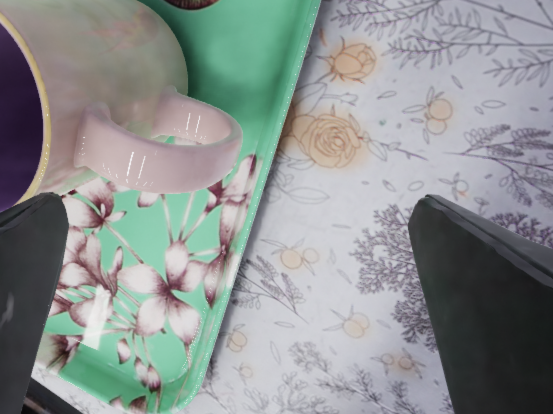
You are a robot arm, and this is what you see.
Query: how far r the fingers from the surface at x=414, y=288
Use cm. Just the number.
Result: 18.3
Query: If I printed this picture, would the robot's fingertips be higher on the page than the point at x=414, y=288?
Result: yes
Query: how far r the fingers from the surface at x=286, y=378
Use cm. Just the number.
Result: 22.1
